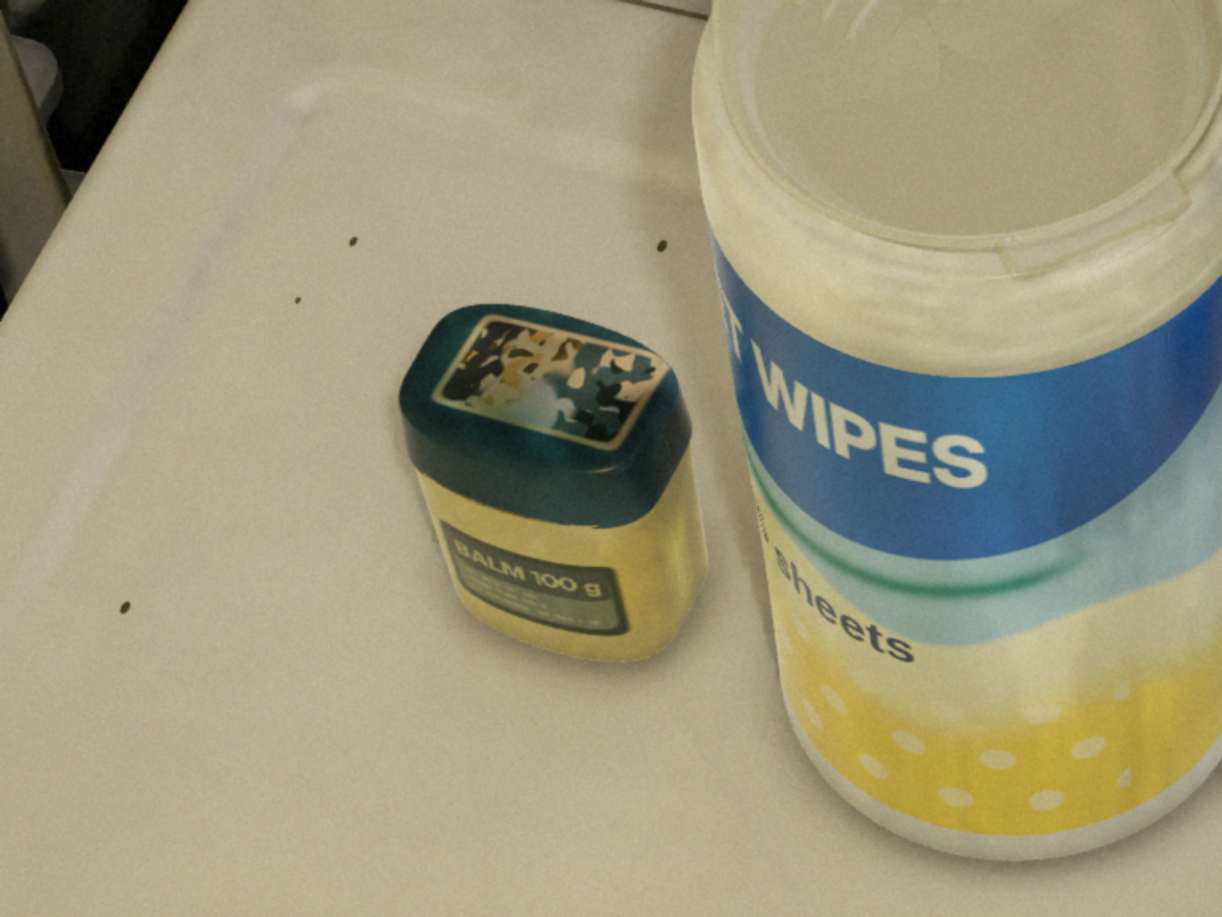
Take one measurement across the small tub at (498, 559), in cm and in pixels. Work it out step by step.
True span ≈ 5.9 cm
Edge pixels: (450, 571), (706, 548)
Span in pixels = √((706 − 450)² + (571 − 548)²) = 257 px
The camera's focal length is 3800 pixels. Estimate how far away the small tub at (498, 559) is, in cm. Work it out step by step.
Depth = focal length × true span ÷ span in pixels = 3800 × 5.9 ÷ 257 = 87.2 cm
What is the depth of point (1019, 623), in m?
0.763
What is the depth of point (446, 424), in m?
0.835
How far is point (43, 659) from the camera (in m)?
0.908
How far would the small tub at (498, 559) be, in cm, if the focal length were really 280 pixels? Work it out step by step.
Depth = focal length × true span ÷ span in pixels = 280 × 5.9 ÷ 257 = 6.4 cm
